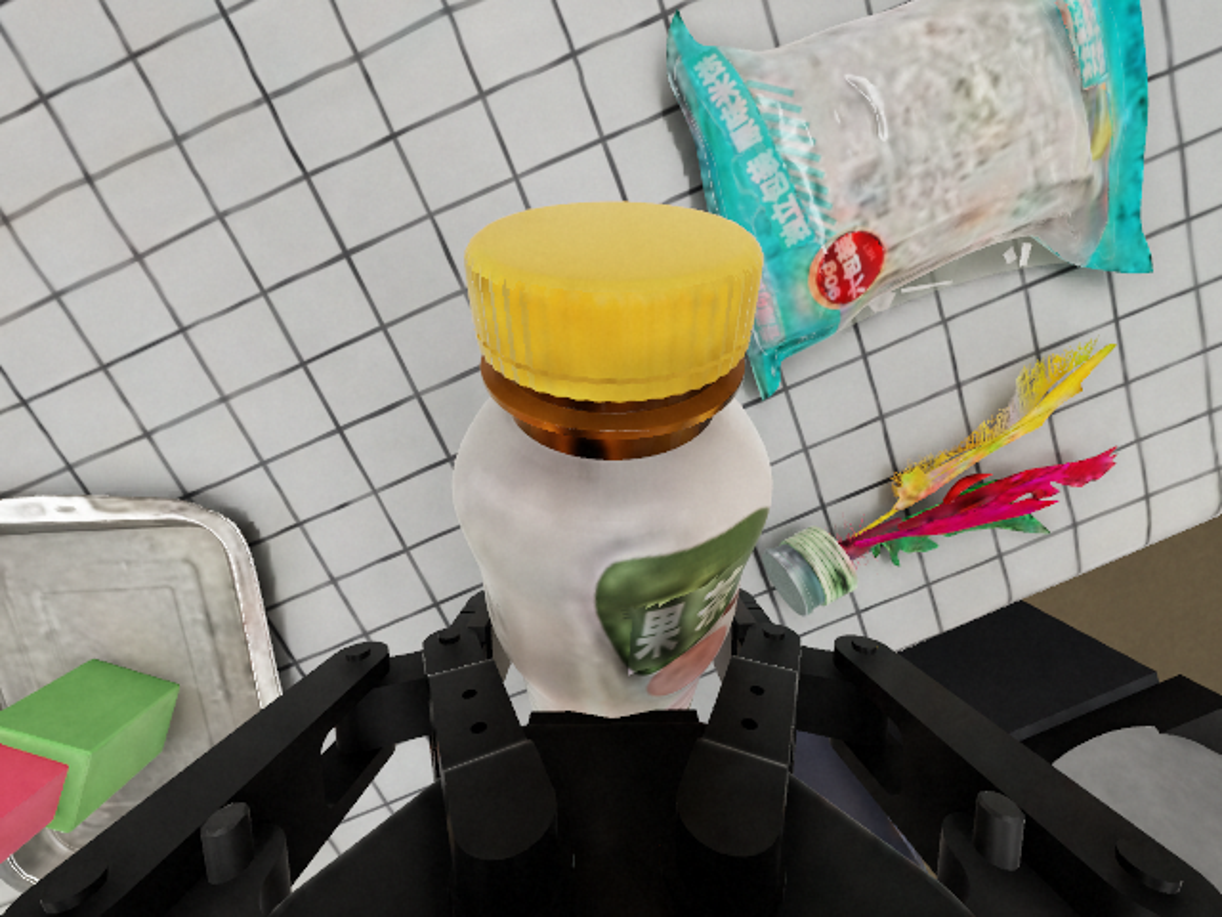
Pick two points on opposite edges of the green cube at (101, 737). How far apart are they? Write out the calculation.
Real size ≈ 7.0 cm
Opposite edges: (65, 674), (127, 782)
Size in the image = √((127 - 65)² + (782 - 674)²) = 125 px
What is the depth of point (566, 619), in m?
0.071
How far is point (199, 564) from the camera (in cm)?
24.8
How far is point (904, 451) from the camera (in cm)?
25.9
